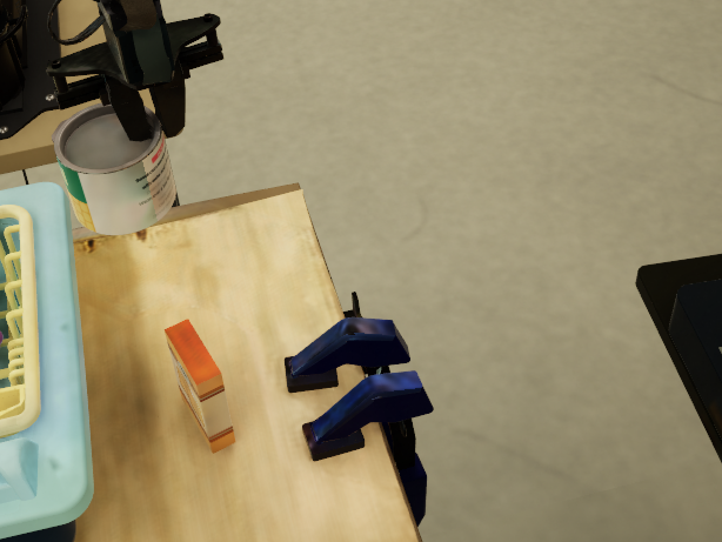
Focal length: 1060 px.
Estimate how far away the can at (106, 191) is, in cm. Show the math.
Physical span ≈ 6.4 cm
Opposite edges: (70, 201), (172, 174)
Apparent span = √((172 − 70)² + (201 − 174)²) = 106 px
Depth = focal length × physical span / apparent span = 1060 × 6.4 / 106 = 64.0 cm
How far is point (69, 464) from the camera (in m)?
0.561
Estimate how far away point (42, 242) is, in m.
0.685
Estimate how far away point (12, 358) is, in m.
0.614
